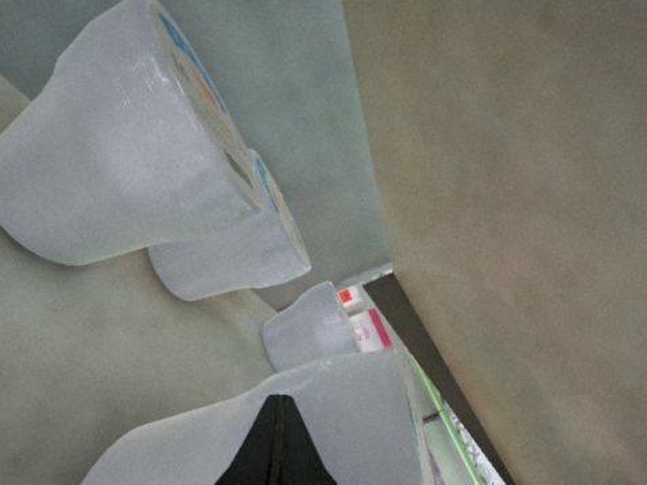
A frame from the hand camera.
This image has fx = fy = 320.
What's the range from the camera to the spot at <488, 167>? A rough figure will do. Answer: Roughly 19 centimeters.
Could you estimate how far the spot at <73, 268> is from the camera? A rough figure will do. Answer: Roughly 20 centimeters.
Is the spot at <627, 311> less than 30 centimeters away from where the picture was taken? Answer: Yes.
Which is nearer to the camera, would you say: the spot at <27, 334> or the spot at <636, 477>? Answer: The spot at <27, 334>.
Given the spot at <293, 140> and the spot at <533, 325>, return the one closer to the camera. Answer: The spot at <533, 325>.
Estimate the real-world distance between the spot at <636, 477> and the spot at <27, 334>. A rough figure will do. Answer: Roughly 33 centimeters.
